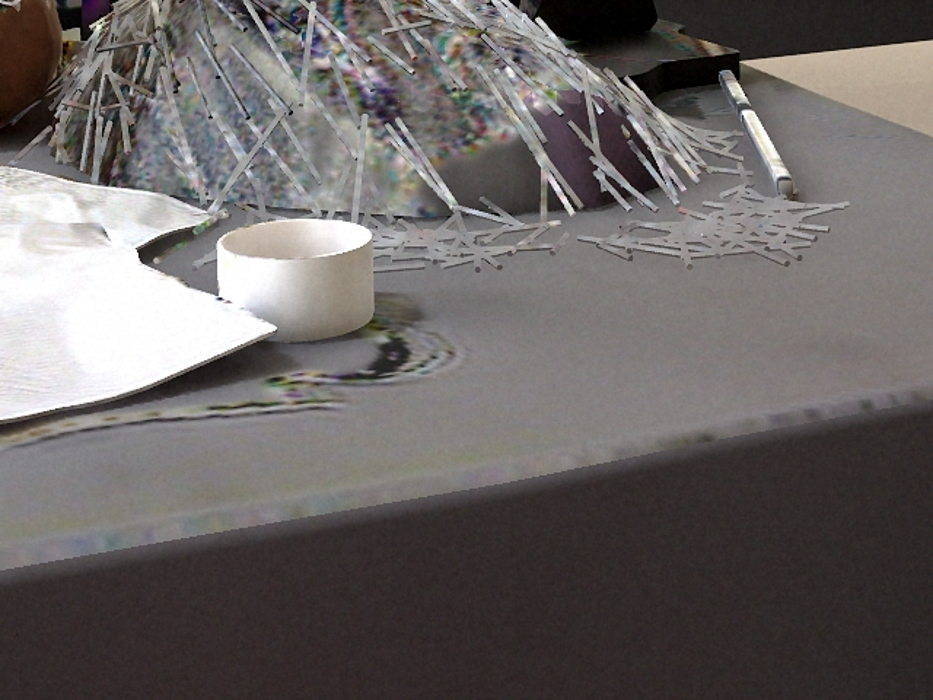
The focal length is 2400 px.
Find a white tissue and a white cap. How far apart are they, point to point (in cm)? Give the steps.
White tissue: at (69, 353), depth ≈ 56.2 cm
White cap: at (333, 289), depth ≈ 57.4 cm
Offset in the image plane ≈ 6.3 cm
Depth offset = 57.4 - 56.2 = 1.2 cm
Straight-line distance = √(offset in the image plane² + depth offset²) = √(6.3² + 1.2²) = 6.4 cm
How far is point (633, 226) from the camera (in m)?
0.658
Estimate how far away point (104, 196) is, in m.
0.687
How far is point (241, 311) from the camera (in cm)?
57.1
